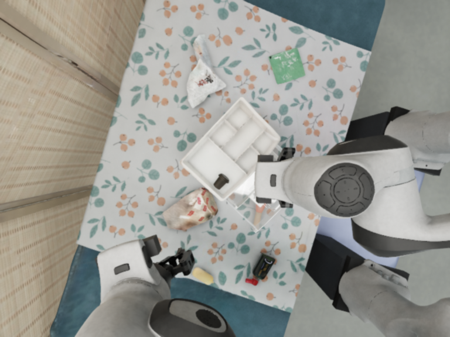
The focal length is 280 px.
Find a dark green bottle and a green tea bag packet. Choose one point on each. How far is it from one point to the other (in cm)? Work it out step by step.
Dark green bottle: pixel (267, 261), depth ≈ 86.6 cm
Green tea bag packet: pixel (282, 66), depth ≈ 87.6 cm
Difference across the image ≈ 60.8 cm
Depth difference = 87.6 - 86.6 = 1.0 cm
Total distance = √(difference across the image² + depth difference²) = √(60.8² + 1.0²) = 60.8 cm
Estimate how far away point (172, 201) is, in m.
0.874
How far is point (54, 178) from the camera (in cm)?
97.3
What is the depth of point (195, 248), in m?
0.883
